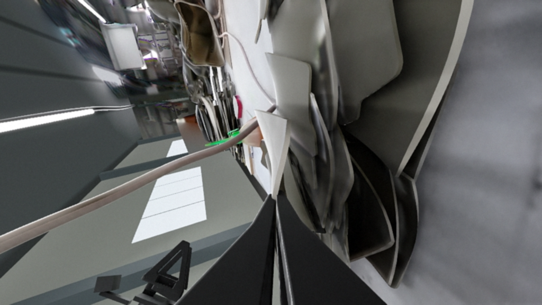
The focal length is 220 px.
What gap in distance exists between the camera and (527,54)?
100mm

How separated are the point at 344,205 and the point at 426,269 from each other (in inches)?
3.73

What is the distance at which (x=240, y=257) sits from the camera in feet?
0.197

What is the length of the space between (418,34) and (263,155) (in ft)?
1.102

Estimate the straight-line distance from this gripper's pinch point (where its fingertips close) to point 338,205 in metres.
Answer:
0.088

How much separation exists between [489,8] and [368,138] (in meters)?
0.090

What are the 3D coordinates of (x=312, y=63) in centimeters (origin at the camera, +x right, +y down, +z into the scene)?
(3.5, -7.4, 18.2)

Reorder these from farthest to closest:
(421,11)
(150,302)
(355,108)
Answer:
(150,302), (355,108), (421,11)

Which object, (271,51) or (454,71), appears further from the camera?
(271,51)

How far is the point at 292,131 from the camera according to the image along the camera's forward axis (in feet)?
0.802

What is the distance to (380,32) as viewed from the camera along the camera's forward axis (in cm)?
11.5

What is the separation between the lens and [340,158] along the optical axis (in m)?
0.168

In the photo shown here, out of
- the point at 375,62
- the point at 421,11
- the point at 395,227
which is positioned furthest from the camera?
the point at 395,227

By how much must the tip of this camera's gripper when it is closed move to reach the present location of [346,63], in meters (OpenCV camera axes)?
(0.050, -0.087, 0.035)

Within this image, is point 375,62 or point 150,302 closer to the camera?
point 375,62

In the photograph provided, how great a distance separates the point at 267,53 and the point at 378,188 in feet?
0.641

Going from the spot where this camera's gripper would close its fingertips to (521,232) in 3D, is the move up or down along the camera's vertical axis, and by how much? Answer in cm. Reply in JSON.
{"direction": "down", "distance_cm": 1.8}

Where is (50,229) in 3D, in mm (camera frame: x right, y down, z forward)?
(-108, 37, 106)

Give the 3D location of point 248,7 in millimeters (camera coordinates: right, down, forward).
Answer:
(-46, -295, 442)

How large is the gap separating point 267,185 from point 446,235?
0.518 meters

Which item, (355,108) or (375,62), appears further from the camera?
(355,108)

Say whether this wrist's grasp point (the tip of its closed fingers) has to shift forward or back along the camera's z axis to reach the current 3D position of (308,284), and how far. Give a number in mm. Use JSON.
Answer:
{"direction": "back", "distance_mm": 68}

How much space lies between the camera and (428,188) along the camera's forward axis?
0.164 metres

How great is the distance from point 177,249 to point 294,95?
33.4 cm

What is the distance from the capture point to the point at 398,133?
0.130 metres

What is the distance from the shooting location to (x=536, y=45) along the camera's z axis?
0.097 m
